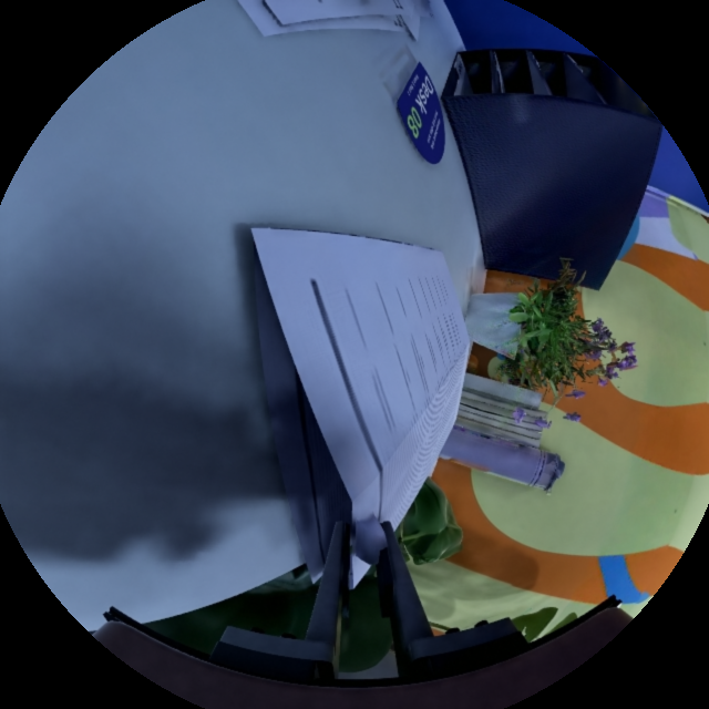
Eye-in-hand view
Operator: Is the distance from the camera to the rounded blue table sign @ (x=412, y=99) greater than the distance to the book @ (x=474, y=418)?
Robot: Nope.
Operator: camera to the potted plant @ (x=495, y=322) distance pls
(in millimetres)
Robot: Estimated at 362 mm.
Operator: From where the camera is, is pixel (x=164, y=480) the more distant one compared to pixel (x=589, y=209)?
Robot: Nope.
